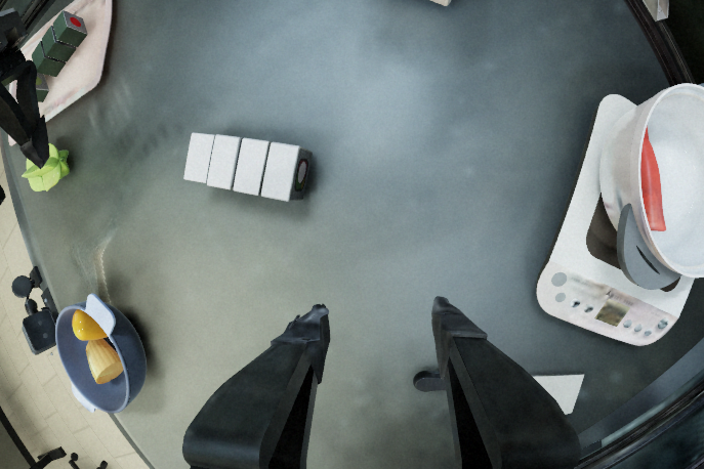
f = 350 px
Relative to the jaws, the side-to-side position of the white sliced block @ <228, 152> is 10.7 cm left.
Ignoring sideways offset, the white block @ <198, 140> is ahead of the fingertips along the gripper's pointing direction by 13.0 cm.
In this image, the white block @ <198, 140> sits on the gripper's left.
